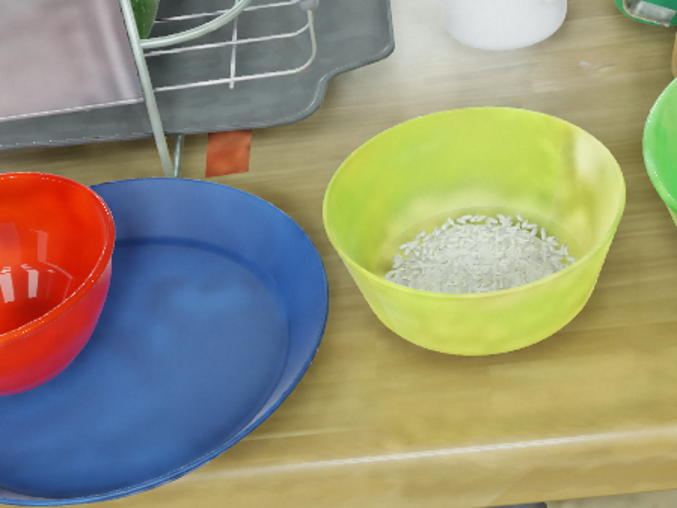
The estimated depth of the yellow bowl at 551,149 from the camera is 0.580 metres.
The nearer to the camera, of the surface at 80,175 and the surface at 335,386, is the surface at 335,386.
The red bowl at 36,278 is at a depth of 0.597 metres.
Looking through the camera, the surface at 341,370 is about 0.549 metres away.
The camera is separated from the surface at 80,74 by 0.598 metres.
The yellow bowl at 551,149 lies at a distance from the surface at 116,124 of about 0.209 metres.
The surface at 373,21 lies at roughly 0.705 metres from the camera.
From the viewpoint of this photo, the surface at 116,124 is 0.653 metres away.
